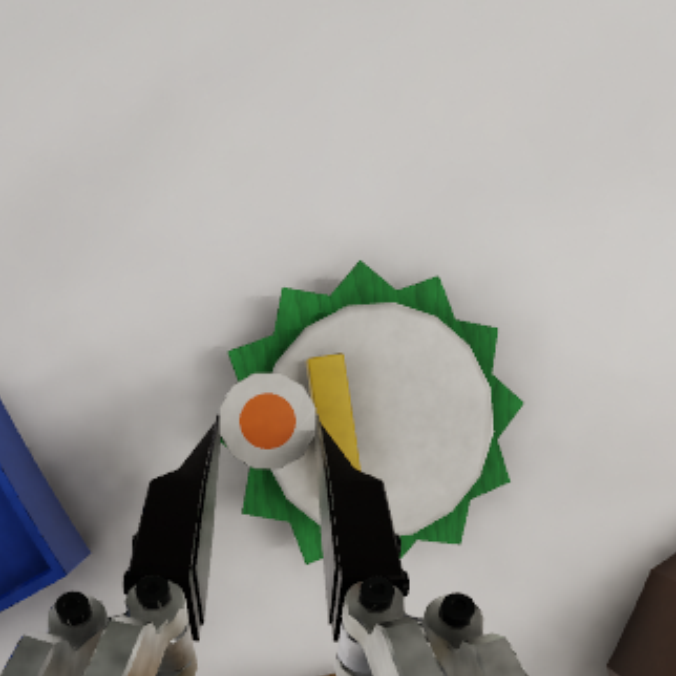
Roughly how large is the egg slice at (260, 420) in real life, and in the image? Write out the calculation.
True span: about 2.3 cm
Edges: (220, 420), (314, 420)
Span in pixels = 314 - 220 = 94 px
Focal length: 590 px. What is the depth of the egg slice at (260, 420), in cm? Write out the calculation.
Distance from the camera = focal length * true span / span in pixels = 590 * 2.3 / 94 = 14.4 cm
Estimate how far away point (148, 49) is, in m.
0.23
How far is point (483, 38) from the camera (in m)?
0.23
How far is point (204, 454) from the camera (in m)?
0.13
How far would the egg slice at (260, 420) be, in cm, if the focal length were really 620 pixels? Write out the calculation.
Distance from the camera = focal length * true span / span in pixels = 620 * 2.3 / 94 = 15.2 cm
